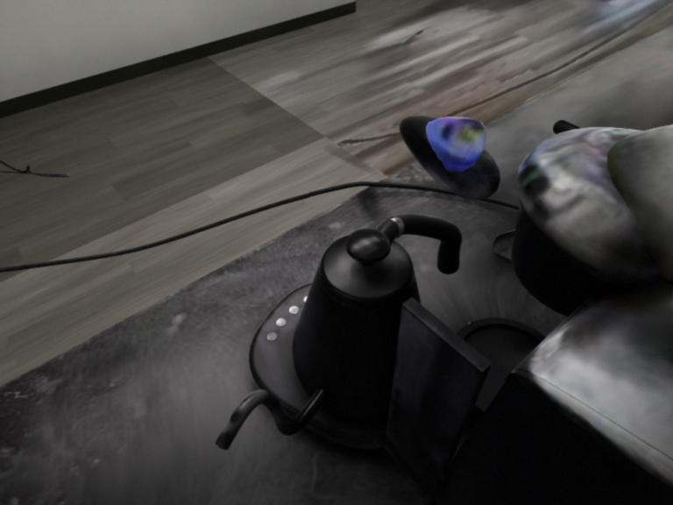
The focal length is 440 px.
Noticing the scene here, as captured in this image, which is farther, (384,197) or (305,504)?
(384,197)

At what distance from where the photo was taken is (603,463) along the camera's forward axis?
0.183 m

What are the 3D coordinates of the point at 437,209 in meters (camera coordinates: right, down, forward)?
(0.150, -0.064, 0.647)

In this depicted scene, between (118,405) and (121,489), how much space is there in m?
0.082

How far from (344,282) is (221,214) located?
1696mm

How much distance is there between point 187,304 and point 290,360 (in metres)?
0.165

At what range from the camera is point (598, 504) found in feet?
0.661

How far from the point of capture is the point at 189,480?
0.392 meters

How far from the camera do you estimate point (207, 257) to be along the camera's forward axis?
1.754 m

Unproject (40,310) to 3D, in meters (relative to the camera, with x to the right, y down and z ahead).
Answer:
(-1.067, 0.210, 1.575)

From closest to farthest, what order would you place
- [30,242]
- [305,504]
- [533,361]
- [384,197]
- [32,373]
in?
[533,361] < [305,504] < [32,373] < [384,197] < [30,242]

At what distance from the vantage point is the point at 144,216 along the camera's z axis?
6.302 ft

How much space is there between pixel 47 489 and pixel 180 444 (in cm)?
11.5

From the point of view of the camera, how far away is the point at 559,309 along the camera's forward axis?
0.260m

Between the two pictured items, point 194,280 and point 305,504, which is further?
point 194,280

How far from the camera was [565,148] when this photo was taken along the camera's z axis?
240 mm

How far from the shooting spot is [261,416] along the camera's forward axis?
433 millimetres
